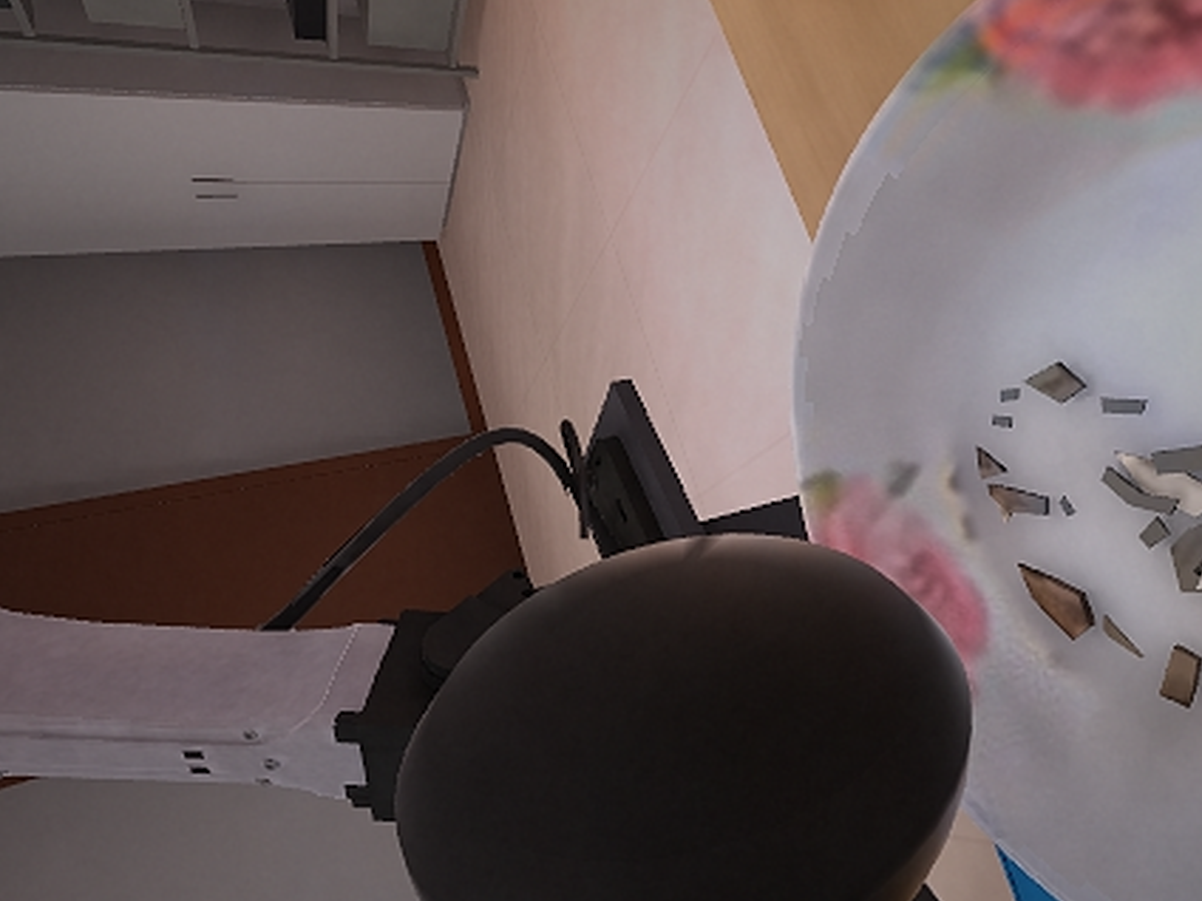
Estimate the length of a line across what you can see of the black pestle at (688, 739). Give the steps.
Actual size ≈ 4.4 cm
Edge pixels: (411, 739), (972, 739)
Size in pixels = 972 − 411 = 561 px
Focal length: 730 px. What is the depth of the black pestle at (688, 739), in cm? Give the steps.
Distance = focal length × actual size / size in pixels = 730 × 4.4 / 561 = 5.7 cm
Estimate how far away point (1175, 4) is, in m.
0.126
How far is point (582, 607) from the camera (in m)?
0.073
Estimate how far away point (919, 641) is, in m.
0.061
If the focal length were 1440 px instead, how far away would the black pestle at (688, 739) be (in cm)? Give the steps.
Distance = focal length × actual size / size in pixels = 1440 × 4.4 / 561 = 11.3 cm
